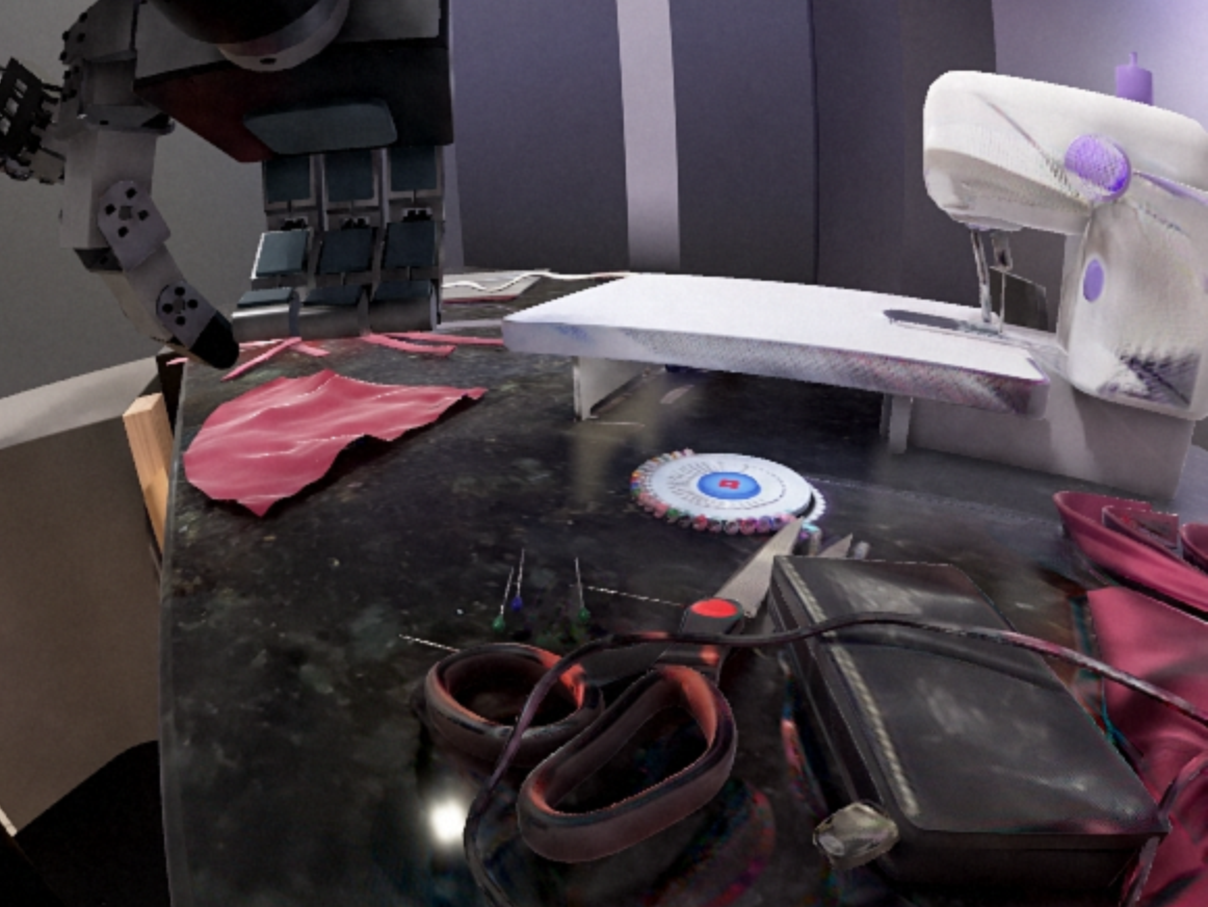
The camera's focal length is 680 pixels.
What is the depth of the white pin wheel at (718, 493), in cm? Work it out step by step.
Real size ≈ 7.7 cm
Opposite edges: (630, 485), (808, 502)
Apparent size = sqrt((808 - 630)^2 + (502 - 485)^2) = 179 px
Depth = focal length * real size / apparent size = 680 * 7.7 / 179 = 29.3 cm
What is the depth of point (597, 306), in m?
0.36
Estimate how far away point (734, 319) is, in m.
0.31
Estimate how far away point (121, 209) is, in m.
0.18
